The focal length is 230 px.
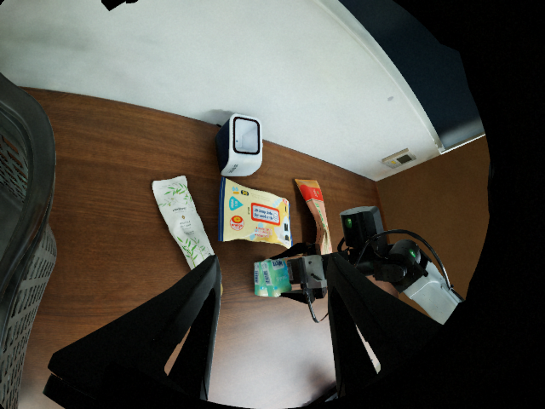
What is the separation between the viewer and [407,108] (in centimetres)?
52.8

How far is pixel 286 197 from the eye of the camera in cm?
62.0

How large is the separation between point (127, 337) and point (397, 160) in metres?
0.976

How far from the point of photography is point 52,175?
8.7cm

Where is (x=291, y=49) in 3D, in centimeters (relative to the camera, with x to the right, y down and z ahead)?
(3.4, -27.2, 34.6)

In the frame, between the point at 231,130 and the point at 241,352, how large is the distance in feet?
1.483

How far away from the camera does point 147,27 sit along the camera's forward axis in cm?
24.8

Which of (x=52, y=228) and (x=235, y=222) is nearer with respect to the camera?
(x=52, y=228)

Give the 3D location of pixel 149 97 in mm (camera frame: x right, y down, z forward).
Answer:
(-253, -220, 397)

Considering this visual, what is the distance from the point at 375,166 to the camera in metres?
0.910

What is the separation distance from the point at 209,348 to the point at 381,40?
539 mm

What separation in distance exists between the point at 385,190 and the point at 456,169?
377 mm

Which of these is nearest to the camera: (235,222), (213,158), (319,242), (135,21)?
(135,21)

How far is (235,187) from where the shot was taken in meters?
0.479

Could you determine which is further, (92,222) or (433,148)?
(433,148)

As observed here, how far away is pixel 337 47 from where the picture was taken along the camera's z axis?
0.343 metres

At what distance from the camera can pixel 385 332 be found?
0.043 m
